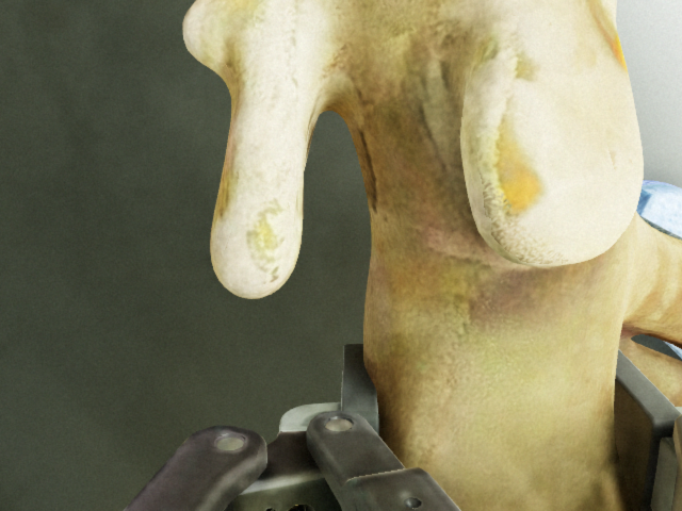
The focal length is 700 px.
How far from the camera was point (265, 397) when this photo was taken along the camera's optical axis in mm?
344

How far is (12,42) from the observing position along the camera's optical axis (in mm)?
295

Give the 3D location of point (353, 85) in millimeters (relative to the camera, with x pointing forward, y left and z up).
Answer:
(125, -2, 31)

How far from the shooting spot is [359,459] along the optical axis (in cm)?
11.0

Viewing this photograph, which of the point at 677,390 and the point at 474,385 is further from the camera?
the point at 677,390

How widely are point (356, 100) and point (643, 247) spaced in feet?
0.24

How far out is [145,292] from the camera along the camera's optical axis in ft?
1.07

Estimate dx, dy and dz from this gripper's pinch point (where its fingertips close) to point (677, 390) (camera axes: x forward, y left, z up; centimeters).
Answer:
(0.1, -5.0, -0.3)

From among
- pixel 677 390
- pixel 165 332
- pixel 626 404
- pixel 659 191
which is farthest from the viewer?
pixel 165 332

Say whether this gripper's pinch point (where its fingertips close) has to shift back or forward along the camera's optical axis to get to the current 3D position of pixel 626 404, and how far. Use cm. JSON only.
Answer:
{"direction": "back", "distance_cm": 3.0}

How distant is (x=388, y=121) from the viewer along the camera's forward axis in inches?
4.83

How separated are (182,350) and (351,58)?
0.24 m

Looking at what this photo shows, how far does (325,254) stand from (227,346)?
0.07m

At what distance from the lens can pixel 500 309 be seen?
0.12m

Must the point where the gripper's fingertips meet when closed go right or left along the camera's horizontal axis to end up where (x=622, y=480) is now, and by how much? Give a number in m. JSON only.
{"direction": "right", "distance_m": 0.023}

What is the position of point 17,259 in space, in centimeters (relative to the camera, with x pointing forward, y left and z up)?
(32.2, 15.0, -0.2)

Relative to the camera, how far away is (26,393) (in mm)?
341

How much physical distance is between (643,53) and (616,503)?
0.23 m

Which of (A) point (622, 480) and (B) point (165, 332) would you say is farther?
(B) point (165, 332)

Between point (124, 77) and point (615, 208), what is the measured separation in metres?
0.25

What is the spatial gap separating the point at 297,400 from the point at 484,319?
0.23m

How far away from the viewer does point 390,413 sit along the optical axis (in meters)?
0.13

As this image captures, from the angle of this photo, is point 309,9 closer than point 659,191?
Yes

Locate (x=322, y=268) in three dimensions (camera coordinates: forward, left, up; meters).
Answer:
(0.326, 0.009, -0.006)

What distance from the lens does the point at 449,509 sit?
93mm

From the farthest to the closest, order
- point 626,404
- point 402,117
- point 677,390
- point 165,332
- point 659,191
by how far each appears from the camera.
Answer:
point 165,332 → point 659,191 → point 677,390 → point 626,404 → point 402,117

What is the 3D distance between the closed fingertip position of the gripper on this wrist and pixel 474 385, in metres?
0.05
